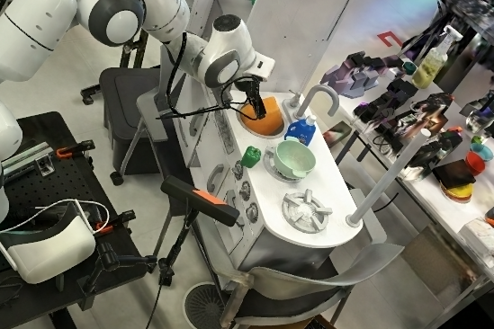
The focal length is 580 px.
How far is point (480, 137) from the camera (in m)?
2.43
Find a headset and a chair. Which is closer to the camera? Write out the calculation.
Headset: at (35, 253), depth ≈ 125.4 cm
Chair: at (302, 297), depth ≈ 194.2 cm
Depths: 125.4 < 194.2
Closer to the camera: headset
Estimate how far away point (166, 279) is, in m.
2.31
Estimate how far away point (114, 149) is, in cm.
252.8
